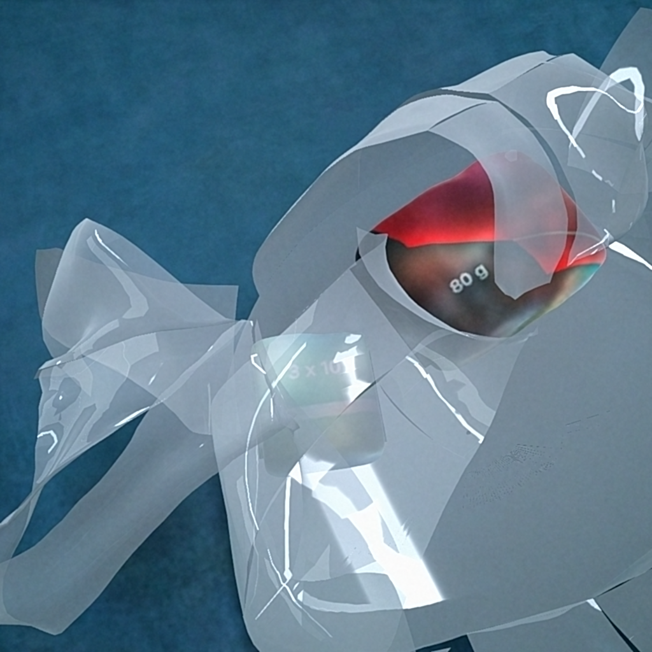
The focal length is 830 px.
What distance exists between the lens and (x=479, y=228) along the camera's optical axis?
1.258 ft

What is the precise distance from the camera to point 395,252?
0.387 m

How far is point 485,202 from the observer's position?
390 millimetres

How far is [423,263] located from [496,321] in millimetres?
43

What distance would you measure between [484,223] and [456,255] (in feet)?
0.070

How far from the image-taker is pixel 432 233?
38.4 centimetres

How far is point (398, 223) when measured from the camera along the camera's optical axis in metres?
0.395

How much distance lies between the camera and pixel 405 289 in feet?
1.264

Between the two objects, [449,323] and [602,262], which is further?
[602,262]

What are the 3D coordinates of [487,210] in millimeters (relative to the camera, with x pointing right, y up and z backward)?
(76, 54, -388)

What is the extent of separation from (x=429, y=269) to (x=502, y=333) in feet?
0.159

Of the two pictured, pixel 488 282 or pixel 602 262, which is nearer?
pixel 488 282

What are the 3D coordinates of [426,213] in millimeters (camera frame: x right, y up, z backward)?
(48, 53, -390)

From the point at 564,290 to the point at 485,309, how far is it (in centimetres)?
4.6

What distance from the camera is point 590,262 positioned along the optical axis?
1.295 ft

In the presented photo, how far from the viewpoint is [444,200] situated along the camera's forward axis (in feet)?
1.285

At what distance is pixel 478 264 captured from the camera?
0.377 meters

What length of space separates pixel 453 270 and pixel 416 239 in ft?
0.077

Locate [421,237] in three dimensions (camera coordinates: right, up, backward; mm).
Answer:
(45, 41, -384)
